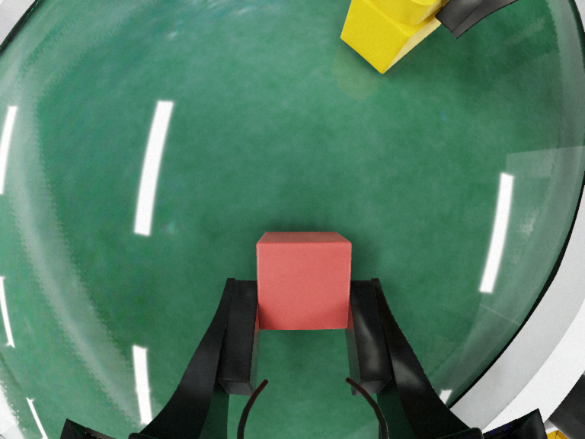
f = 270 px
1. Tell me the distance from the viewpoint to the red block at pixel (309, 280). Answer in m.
0.100
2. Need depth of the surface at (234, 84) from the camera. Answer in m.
0.130
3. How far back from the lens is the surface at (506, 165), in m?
0.131
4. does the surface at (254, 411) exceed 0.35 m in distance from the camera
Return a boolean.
false
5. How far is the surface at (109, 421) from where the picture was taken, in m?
0.147
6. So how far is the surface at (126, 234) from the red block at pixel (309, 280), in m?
0.108
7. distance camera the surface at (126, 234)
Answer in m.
0.136
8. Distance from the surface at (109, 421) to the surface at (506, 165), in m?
0.351
